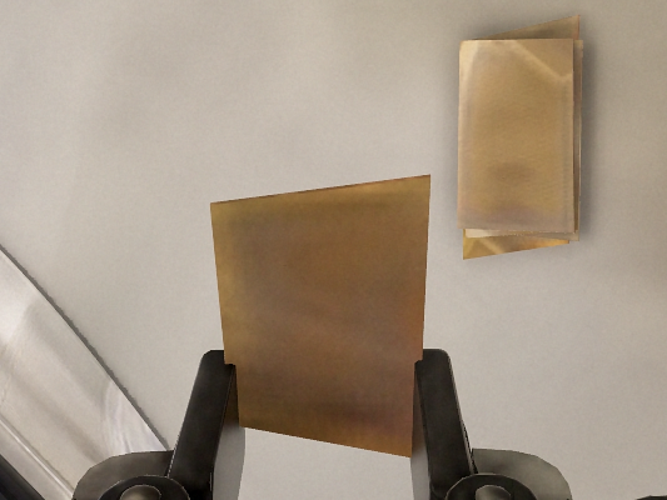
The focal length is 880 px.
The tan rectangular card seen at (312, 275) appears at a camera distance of 5.4 inches.
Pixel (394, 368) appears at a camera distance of 5.6 inches.
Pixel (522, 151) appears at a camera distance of 11.5 inches.
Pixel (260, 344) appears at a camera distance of 5.6 inches.
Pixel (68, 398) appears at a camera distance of 16.5 inches.
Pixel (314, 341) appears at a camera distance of 5.6 inches.
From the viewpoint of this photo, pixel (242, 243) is 5.3 inches away.
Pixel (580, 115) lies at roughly 11.1 inches from the camera.
